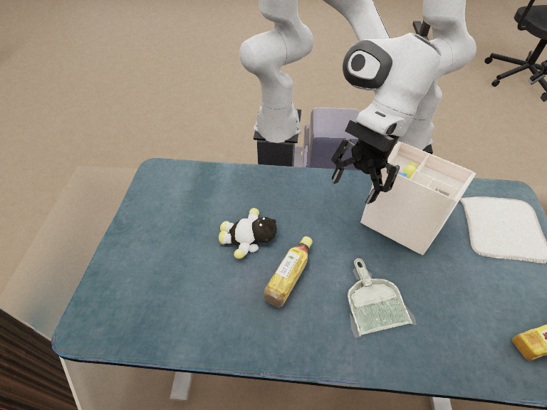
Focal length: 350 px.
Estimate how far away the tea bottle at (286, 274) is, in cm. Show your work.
Physical size ≈ 19.4 cm
Edges: (270, 303), (304, 244)
Size in pixels = √((304 - 270)² + (303 - 244)²) = 68 px
Depth = focal length · physical size / size in pixels = 350 · 19.4 / 68 = 99.9 cm
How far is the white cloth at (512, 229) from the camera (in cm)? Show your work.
Physical size ≈ 22.0 cm
Edges: (467, 225), (542, 232)
Size in pixels = √((542 - 467)² + (232 - 225)²) = 75 px
Depth = focal length · physical size / size in pixels = 350 · 22.0 / 75 = 102.7 cm
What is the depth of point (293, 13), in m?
1.018
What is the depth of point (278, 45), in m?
1.074
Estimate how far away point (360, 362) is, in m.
0.846
